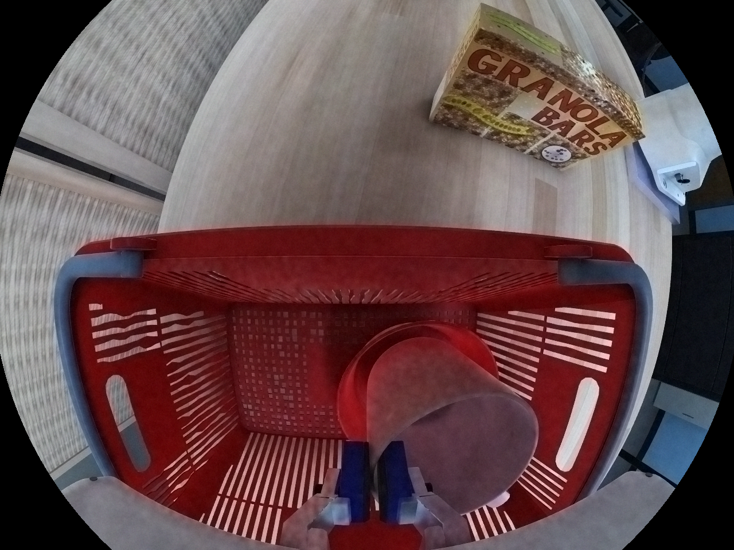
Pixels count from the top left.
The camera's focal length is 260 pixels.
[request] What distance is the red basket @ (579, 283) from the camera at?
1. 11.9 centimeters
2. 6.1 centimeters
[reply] 2. 6.1 centimeters
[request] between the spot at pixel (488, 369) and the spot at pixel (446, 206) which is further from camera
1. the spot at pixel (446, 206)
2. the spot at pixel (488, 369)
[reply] 1. the spot at pixel (446, 206)
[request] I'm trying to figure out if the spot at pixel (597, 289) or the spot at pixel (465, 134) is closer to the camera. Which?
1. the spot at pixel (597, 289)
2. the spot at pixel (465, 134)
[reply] 1. the spot at pixel (597, 289)
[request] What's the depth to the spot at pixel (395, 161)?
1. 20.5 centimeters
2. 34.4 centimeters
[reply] 1. 20.5 centimeters
